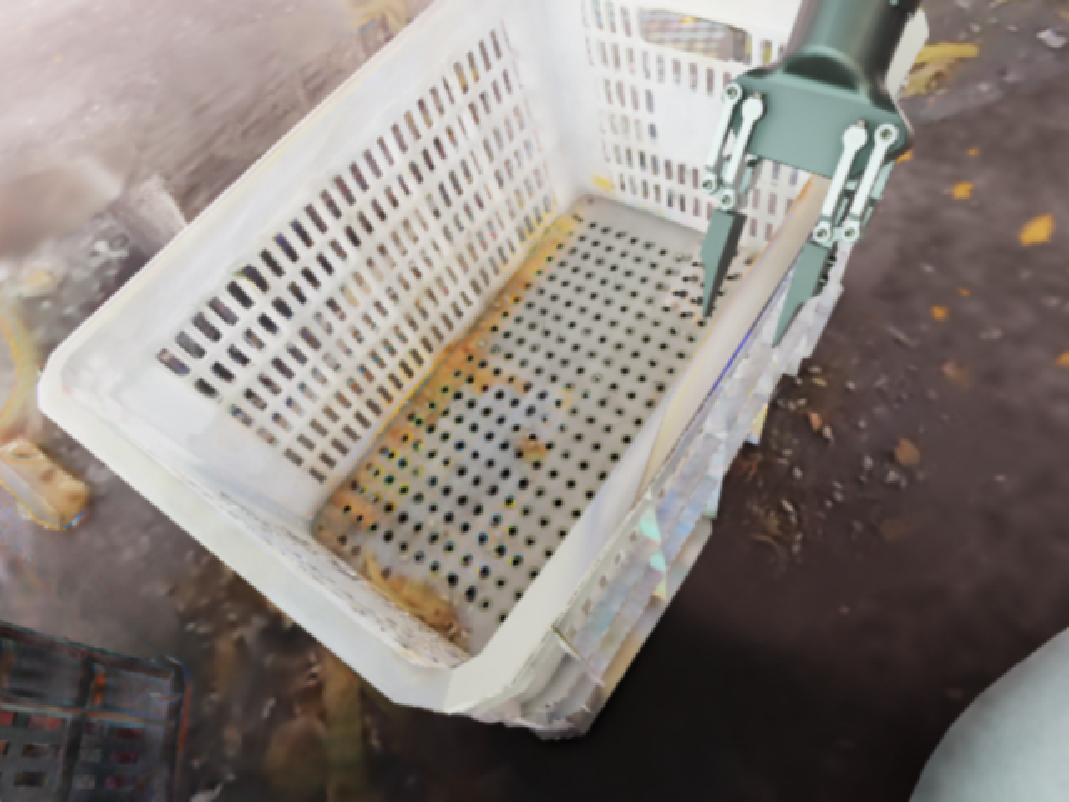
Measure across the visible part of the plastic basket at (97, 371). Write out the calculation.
Real size ≈ 39.1 cm
Edge pixels: (309, 113), (731, 462)
Apparent size = sqrt((731 - 309)^2 + (462 - 113)^2) = 548 px
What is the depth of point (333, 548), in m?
0.63
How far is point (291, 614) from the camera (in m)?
0.31
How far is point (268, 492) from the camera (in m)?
0.59
